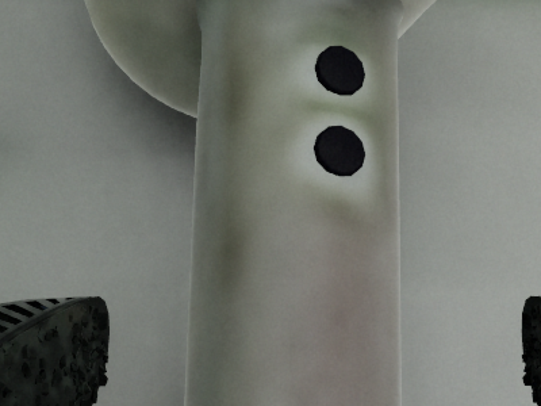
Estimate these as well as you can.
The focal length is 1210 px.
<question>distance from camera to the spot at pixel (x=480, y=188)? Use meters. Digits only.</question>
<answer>0.302</answer>
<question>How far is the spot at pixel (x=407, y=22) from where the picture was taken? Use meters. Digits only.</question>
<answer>0.253</answer>
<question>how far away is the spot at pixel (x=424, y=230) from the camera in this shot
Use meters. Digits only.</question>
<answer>0.292</answer>
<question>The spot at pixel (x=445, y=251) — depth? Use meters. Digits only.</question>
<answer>0.289</answer>
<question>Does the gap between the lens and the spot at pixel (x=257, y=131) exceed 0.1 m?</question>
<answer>Yes</answer>
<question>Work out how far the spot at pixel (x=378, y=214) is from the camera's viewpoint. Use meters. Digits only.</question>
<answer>0.214</answer>
